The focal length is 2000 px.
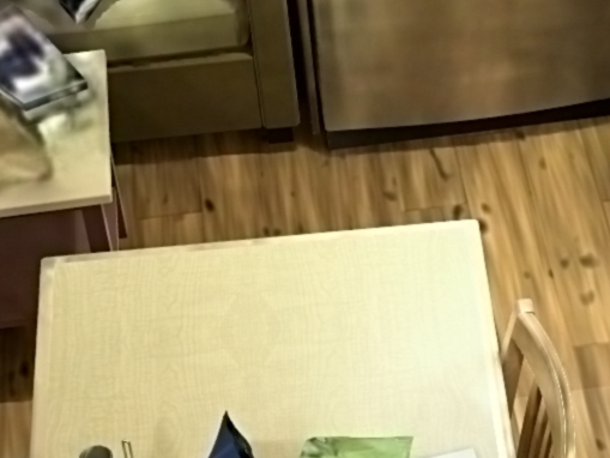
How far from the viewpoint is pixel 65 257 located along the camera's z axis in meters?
3.453

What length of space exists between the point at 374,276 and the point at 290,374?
25.4 centimetres

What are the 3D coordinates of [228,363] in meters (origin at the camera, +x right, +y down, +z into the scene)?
(-0.124, 0.218, 3.244)

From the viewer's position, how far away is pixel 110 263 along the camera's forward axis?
343.3 centimetres

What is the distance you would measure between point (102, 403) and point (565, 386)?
29.27 inches

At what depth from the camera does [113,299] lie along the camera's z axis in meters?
3.370

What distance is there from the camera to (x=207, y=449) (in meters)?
3.117

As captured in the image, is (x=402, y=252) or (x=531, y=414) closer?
(x=531, y=414)

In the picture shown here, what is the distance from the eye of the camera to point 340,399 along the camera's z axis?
316.9 cm

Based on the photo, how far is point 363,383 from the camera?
3.191 m

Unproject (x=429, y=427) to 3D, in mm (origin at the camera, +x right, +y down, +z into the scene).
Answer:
(194, 309, 3114)

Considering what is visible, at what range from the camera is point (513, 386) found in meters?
3.256

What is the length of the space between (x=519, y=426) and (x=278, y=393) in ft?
3.455

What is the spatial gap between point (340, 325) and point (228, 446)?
612 mm

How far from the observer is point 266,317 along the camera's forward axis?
3.313 m

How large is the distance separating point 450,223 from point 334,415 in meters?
0.467

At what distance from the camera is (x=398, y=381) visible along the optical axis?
318.7cm

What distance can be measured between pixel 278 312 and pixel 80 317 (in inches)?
12.99

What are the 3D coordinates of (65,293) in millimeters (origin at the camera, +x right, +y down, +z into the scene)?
(-403, 108, 3389)
